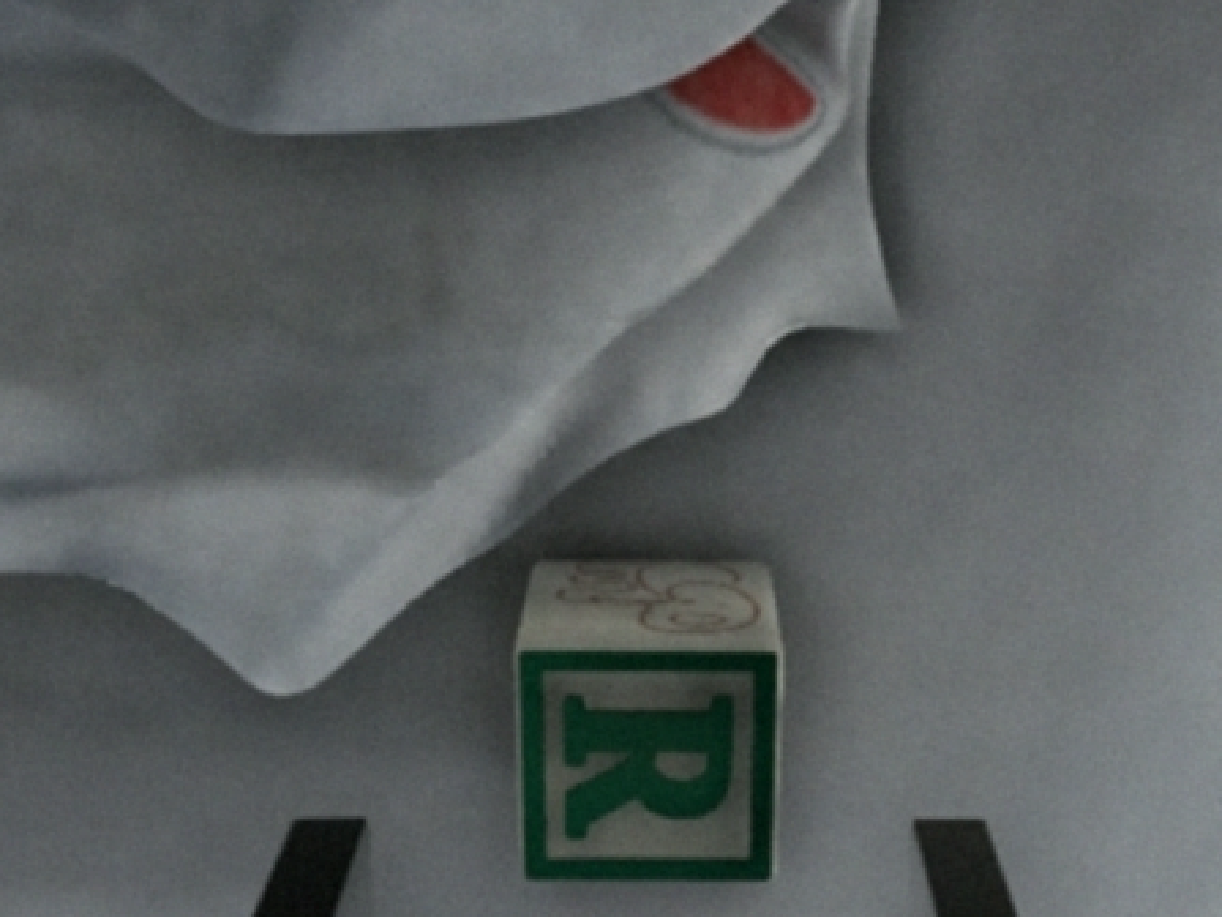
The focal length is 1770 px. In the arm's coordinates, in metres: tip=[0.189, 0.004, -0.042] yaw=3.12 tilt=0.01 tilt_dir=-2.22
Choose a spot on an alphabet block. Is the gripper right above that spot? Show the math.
Alphabet block: at (636, 795)
Spot straight below the gripper: (644, 780)
Offset right in the picture: about -0.001 m
Offset up in the picture: about -0.002 m
Picture right, in the arm's axes = (cos(yaw), sin(yaw)) = (cos(3.12), sin(3.12)) = (-1.000, 0.022)
Picture up, in the arm's axes = (-sin(yaw), cos(yaw)) = (-0.022, -1.000)
Move = offset right * picture right + offset up * picture up = -0.001 * (-1.000, 0.022) + (-0.002) * (-0.022, -1.000) = (0.001, 0.002) m
New position = tip + move = (0.189, 0.004) + (0.001, 0.002) = (0.190, 0.006) m
Distance to move = sqrt(0.001^2 + 0.002^2) = 0.002 m
Lined up (within 0.02 m)? 0.002 < 0.02, so yes
